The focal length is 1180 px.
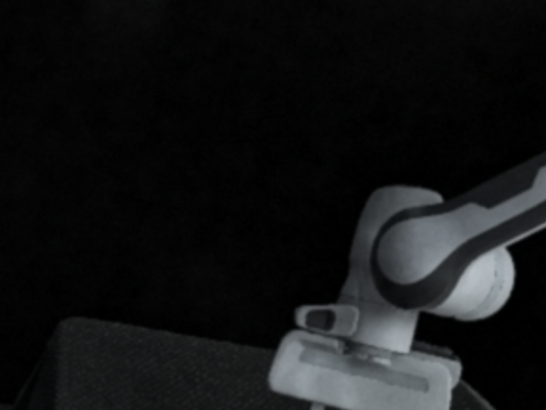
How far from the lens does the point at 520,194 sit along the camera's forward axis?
3.650 feet

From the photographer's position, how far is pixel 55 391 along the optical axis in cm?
141.9

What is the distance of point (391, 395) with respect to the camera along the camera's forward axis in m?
1.270

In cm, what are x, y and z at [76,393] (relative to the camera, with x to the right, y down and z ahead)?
(-24.1, 23.1, 142.6)

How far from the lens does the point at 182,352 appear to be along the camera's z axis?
155.9 cm

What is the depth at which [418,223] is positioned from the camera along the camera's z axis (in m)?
1.148

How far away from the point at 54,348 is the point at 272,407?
0.963ft

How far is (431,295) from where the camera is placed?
44.77 inches

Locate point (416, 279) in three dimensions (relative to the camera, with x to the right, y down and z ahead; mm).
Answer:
(137, 72, 1135)

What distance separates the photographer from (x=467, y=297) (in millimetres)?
1179

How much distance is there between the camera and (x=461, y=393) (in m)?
1.681

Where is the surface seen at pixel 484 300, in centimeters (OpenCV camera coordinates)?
(21.6, 9.8, 120.7)

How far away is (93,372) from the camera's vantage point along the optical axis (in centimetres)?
146.8
